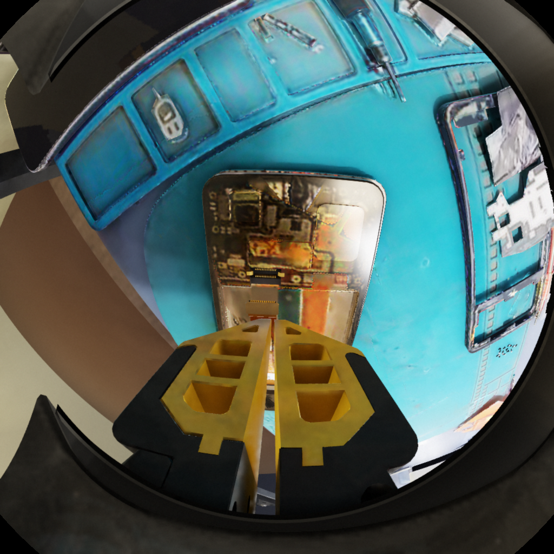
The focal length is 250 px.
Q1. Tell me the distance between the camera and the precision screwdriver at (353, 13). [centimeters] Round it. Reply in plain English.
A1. The precision screwdriver at (353, 13) has a depth from the camera of 5 centimetres.

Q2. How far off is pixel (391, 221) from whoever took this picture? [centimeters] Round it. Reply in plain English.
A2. Measured from the camera, pixel (391, 221) is 10 centimetres away.

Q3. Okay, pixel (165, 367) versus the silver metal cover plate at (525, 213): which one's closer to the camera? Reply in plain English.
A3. Weighing pixel (165, 367) against the silver metal cover plate at (525, 213) for camera distance, the nearer is pixel (165, 367).

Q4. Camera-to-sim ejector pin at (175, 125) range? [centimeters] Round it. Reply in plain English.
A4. The photo places the sim ejector pin at (175, 125) at a depth of 8 centimetres.

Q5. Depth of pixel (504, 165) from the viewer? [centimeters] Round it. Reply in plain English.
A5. Looking through the camera, pixel (504, 165) is about 8 centimetres away.

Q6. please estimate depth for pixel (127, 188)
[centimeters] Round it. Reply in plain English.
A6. In camera coordinates, pixel (127, 188) has a depth of 10 centimetres.

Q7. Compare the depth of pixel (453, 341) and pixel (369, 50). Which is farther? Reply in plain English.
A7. Of pixel (453, 341) and pixel (369, 50), the more distant from the viewpoint is pixel (453, 341).

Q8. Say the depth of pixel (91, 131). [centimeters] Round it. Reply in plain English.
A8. From the lens, pixel (91, 131) is about 8 centimetres away.

